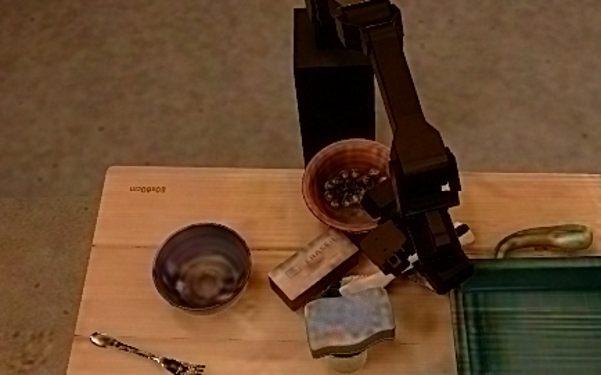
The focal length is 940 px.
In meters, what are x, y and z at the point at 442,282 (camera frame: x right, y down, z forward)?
(0.191, 0.128, 1.255)

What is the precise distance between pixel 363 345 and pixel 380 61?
0.368m

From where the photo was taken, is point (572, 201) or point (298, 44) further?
point (298, 44)

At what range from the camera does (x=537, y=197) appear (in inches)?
56.96

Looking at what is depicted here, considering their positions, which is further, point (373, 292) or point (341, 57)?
point (341, 57)

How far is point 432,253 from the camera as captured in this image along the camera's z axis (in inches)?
45.46

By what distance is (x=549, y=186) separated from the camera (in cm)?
145.6

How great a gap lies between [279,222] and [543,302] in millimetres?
415

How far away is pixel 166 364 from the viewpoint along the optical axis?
1.331 m

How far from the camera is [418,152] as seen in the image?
1.150m

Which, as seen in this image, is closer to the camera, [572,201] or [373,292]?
[373,292]

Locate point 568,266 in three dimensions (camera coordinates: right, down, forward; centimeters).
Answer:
(37.3, 11.0, 129.7)

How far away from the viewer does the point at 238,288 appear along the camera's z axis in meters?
1.378

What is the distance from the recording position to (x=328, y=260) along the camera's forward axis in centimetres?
136.3

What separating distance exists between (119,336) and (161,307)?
2.85 inches

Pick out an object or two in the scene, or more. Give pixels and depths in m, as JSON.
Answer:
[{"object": "metal fork", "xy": [99, 339], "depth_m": 1.365}, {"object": "rectangular block", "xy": [335, 251], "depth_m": 1.371}, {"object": "dark bowl", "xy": [201, 270], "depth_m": 1.411}, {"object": "green toy chilli", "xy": [579, 241], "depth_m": 1.365}]

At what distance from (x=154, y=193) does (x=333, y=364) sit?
1.380 ft

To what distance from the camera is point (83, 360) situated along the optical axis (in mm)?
1353
